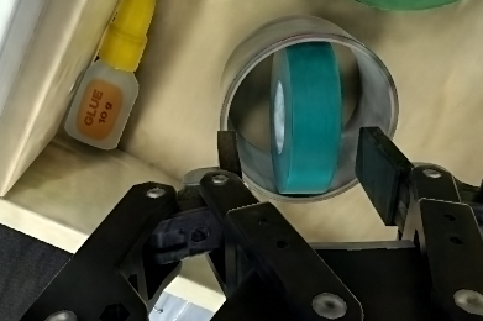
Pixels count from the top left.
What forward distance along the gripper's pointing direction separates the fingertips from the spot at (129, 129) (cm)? 7.3 centimetres.
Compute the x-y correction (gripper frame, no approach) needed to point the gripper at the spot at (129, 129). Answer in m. Left: 0.082 metres and down: 0.021 metres.
